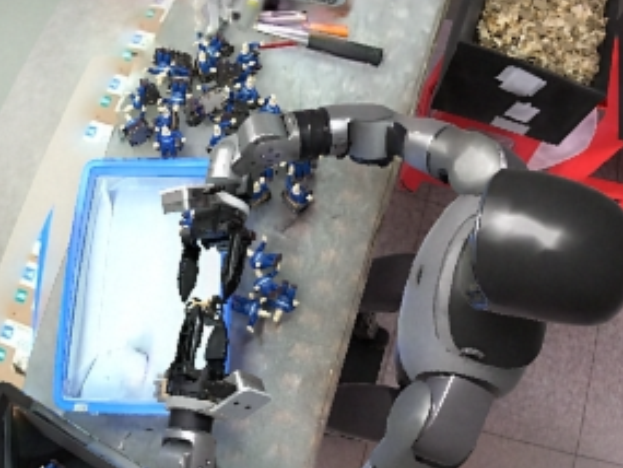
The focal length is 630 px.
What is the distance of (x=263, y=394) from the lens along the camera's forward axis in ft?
2.05

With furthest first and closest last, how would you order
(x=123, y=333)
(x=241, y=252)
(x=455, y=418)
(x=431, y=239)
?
(x=123, y=333), (x=241, y=252), (x=431, y=239), (x=455, y=418)

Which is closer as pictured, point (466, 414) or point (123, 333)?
point (466, 414)

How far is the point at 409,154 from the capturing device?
727 mm

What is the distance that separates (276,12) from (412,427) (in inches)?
30.77

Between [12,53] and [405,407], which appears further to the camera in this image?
[12,53]

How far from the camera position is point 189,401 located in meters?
0.63

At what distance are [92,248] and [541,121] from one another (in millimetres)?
922

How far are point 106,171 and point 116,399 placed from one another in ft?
1.13

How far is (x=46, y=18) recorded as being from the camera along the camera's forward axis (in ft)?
3.46

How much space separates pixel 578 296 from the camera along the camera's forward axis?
407 mm

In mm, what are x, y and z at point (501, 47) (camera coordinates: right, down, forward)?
(351, -360, 1116)

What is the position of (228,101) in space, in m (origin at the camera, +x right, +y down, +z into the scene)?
(-0.132, -0.207, 0.965)

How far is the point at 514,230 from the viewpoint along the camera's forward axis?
16.31 inches

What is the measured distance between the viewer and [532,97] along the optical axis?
1.18m

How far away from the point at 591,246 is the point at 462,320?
0.649 ft

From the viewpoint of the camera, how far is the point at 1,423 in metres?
0.75
